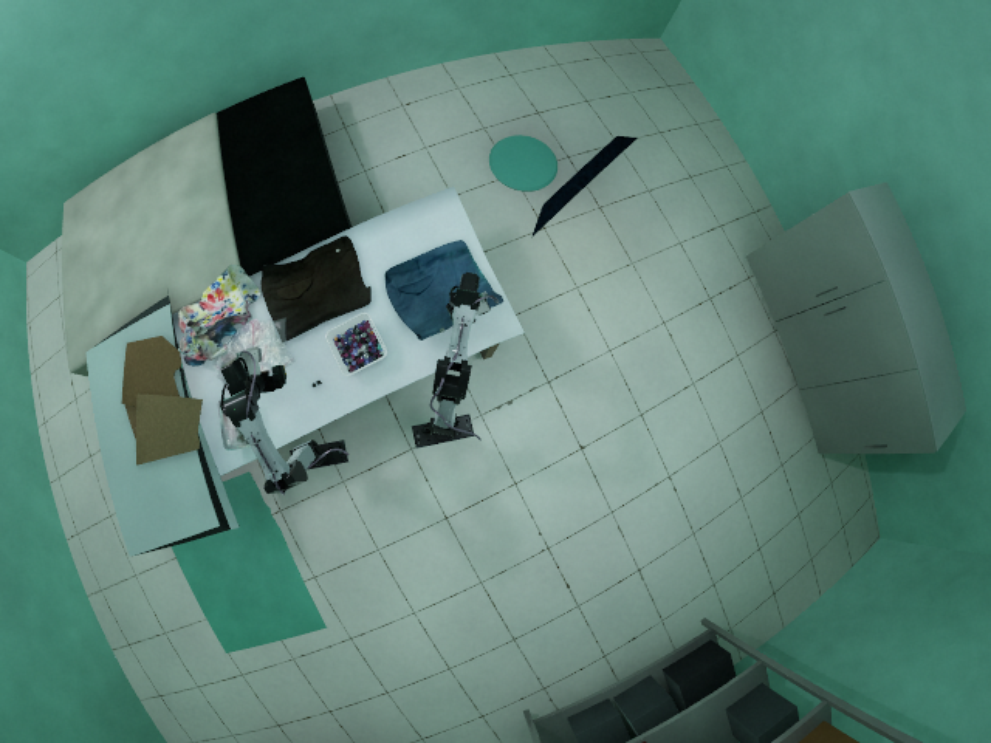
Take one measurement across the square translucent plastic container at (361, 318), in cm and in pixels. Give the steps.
Real size ≈ 18.3 cm
Edge pixels: (333, 355), (379, 332)
Apparent size = √((379 - 333)² + (355 - 332)²) = 51 px
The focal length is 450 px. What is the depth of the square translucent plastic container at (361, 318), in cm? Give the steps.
Distance from the camera = focal length · real size / apparent size = 450 · 18.3 / 51 = 161.5 cm
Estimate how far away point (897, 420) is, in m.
1.442
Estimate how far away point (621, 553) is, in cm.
188.3
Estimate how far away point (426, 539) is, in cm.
179.9
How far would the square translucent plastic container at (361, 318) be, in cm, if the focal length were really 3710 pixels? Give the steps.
Distance from the camera = focal length · real size / apparent size = 3710 · 18.3 / 51 = 1331.2 cm
